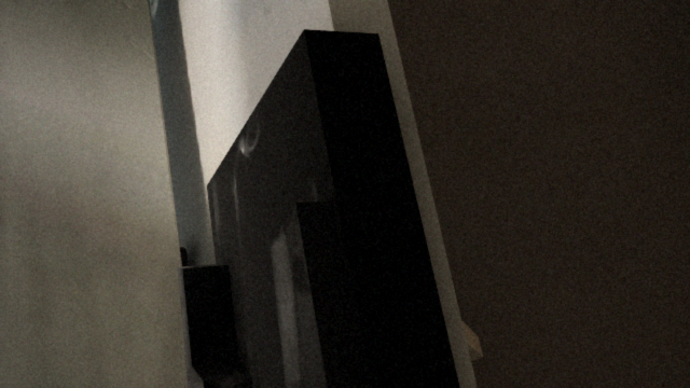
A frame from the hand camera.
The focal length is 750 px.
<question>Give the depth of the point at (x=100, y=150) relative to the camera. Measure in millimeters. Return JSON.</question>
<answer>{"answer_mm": 312}</answer>
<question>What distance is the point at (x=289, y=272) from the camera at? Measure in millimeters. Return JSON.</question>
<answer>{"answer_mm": 154}</answer>
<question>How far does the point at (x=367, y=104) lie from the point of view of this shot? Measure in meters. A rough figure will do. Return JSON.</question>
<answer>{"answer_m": 0.16}</answer>
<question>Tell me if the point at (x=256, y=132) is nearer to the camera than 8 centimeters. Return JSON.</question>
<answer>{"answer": false}</answer>
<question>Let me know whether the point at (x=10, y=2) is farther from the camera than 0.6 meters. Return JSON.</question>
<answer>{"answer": false}</answer>
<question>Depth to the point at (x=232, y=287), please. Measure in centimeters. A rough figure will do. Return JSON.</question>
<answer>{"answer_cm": 22}</answer>
